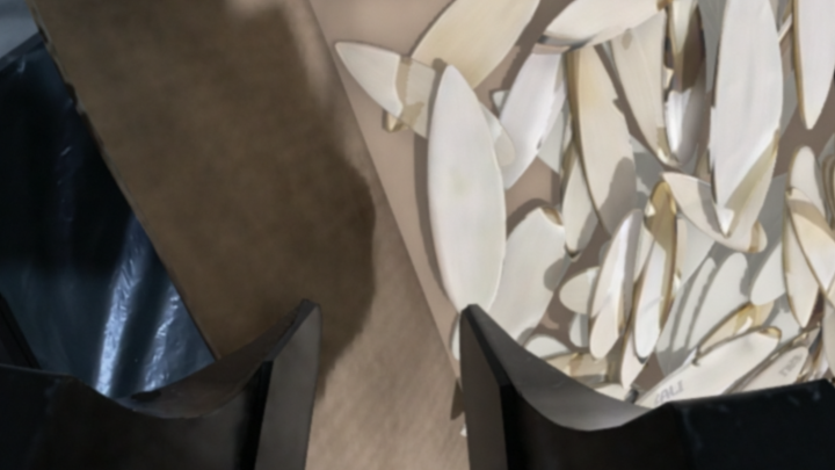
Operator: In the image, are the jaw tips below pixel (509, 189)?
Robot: yes
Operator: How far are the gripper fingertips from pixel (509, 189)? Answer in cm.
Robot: around 9.7 cm
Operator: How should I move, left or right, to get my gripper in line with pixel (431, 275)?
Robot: right
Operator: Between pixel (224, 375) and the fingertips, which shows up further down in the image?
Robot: pixel (224, 375)
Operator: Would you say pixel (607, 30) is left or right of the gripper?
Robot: right
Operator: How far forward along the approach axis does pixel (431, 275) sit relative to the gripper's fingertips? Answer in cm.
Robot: around 5.7 cm
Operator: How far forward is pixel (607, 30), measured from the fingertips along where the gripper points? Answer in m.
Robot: around 0.097 m
